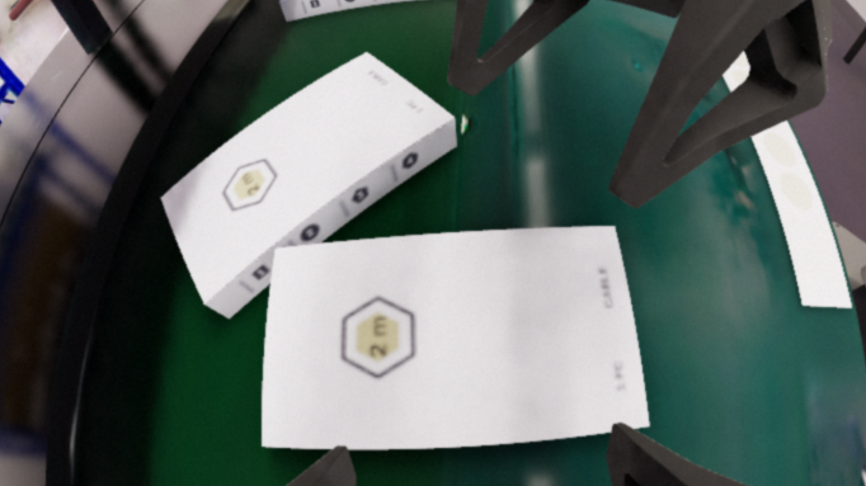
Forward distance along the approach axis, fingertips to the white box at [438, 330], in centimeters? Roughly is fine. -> 9 centimeters
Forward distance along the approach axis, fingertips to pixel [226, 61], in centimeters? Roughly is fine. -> 32 centimeters
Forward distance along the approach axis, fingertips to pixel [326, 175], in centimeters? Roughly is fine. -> 16 centimeters
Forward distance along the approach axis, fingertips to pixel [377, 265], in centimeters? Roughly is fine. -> 12 centimeters
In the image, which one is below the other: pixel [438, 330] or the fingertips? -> The fingertips
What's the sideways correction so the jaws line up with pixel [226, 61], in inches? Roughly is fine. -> Left: 10 inches
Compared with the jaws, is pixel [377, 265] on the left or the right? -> Left
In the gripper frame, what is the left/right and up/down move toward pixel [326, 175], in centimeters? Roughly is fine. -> Left: 9 centimeters / up: 6 centimeters
